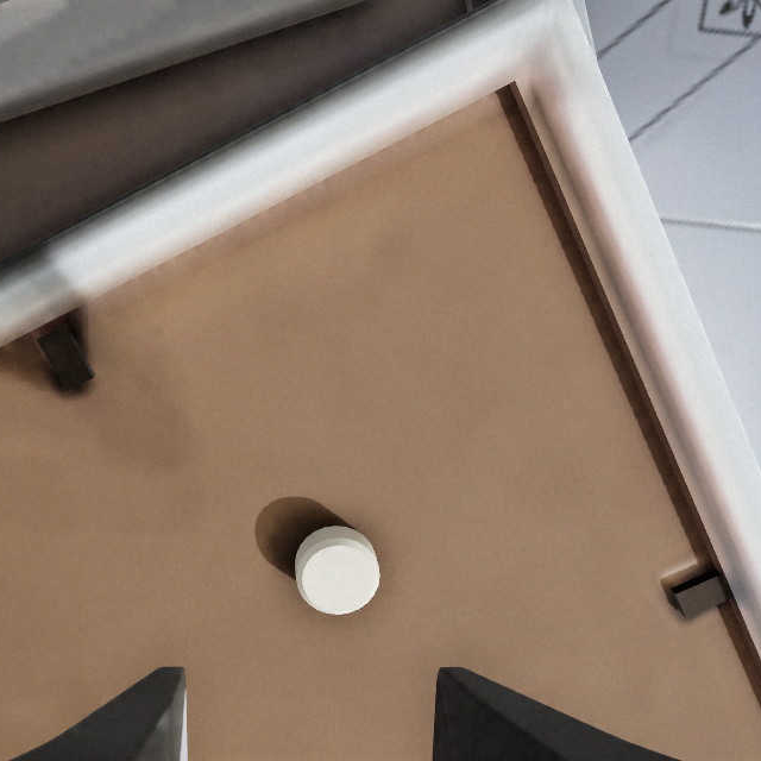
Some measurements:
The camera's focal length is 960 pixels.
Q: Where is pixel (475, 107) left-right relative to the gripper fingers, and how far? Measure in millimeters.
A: right by 22 millimeters
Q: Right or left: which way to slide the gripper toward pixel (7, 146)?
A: left
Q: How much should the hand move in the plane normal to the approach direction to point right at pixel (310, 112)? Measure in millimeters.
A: right by 1 millimeter, up by 64 millimeters
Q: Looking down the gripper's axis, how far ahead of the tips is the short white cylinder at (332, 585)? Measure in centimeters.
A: 2.9 centimeters
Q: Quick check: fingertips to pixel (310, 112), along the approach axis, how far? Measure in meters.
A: 0.031 meters
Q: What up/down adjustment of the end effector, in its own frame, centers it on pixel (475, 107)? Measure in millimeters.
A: up by 65 millimeters
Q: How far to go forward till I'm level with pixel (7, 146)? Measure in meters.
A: 0.065 meters
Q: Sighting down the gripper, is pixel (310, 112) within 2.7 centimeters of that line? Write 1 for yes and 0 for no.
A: 0
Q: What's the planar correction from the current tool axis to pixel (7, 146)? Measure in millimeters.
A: left by 45 millimeters, up by 60 millimeters
